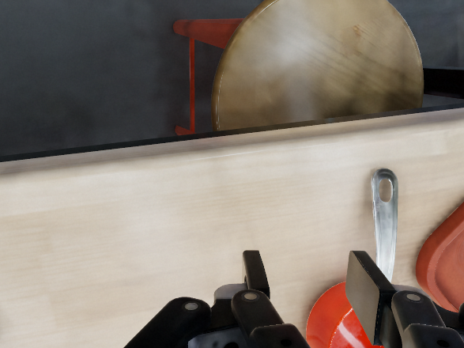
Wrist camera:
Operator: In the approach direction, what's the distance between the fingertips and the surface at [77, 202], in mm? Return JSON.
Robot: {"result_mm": 55}
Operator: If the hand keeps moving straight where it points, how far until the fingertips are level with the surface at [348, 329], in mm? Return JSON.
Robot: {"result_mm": 91}
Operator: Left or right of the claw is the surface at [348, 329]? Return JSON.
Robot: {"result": "right"}
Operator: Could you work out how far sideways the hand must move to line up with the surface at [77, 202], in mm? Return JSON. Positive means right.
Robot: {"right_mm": -117}
